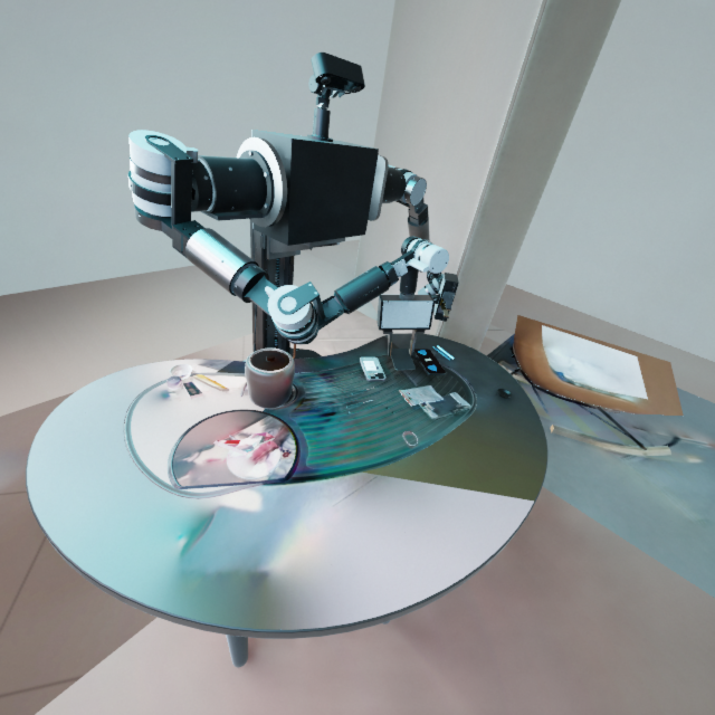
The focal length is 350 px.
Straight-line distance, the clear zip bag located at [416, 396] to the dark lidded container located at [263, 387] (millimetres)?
425 mm
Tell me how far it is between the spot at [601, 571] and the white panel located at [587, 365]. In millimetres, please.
914 mm
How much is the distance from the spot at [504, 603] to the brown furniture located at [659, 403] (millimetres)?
1235 mm
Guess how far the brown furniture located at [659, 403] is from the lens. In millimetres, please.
1664 mm
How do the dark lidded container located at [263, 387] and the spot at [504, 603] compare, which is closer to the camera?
the dark lidded container located at [263, 387]
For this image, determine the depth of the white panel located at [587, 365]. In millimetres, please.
1749 mm
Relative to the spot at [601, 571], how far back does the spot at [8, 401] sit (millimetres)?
259 mm
